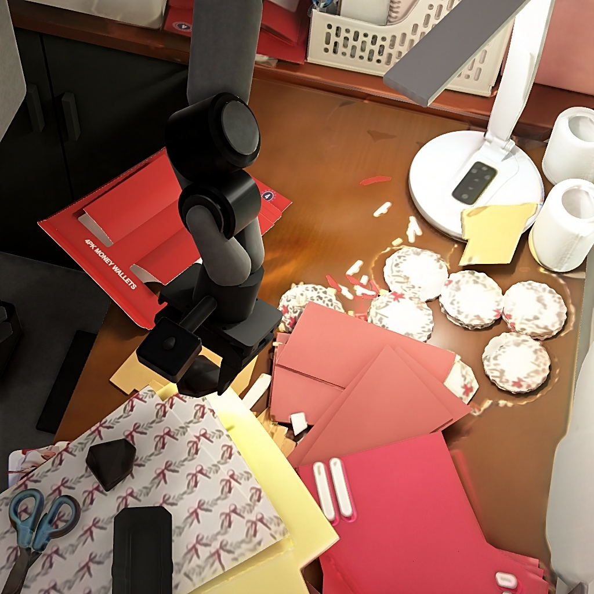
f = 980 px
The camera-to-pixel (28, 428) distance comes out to 1637 millimeters.
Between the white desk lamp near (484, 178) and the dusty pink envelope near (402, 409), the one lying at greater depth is the white desk lamp.
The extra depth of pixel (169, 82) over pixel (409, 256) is 220 millimeters.
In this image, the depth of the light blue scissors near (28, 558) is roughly 916 millimeters.
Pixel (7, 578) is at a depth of 907 millimeters.
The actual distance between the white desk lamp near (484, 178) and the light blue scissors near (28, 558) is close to 709 millimeters.
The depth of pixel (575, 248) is 1170 millimeters.
